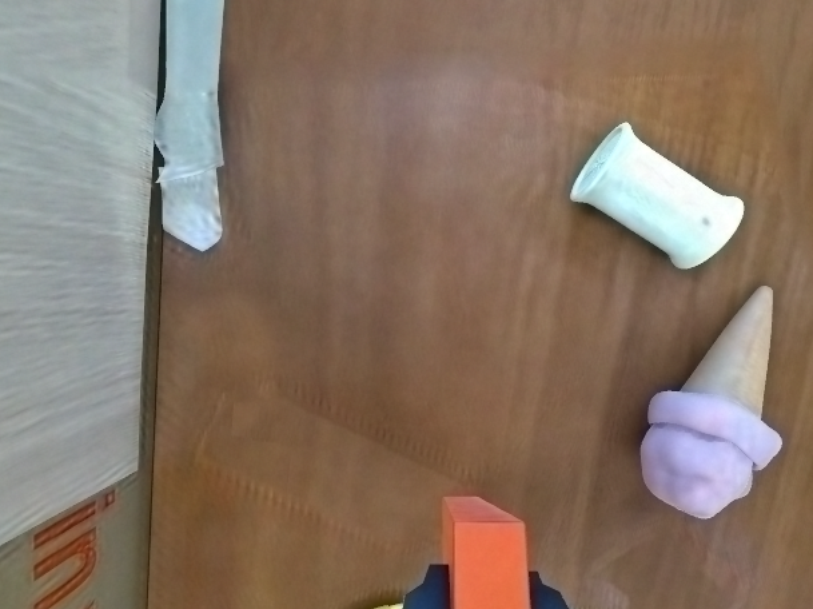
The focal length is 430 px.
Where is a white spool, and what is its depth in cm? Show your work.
Position in the image: (632, 175)
Endpoints: (591, 155), (723, 245)
Size in the image = sqrt((723 - 591)^2 + (245 - 155)^2) = 160 px
Real size ≈ 5.6 cm
Distance = focal length * real size / size in the image = 430 * 5.6 / 160 = 15.1 cm
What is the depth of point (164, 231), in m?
0.170
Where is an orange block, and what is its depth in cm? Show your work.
Position in the image: (495, 537)
Endpoints: (451, 605), (529, 600)
Size in the image = sqrt((529 - 451)^2 + (605 - 600)^2) = 78 px
Real size ≈ 1.4 cm
Distance = focal length * real size / size in the image = 430 * 1.4 / 78 = 7.7 cm
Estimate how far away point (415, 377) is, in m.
0.180
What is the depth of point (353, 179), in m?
0.169
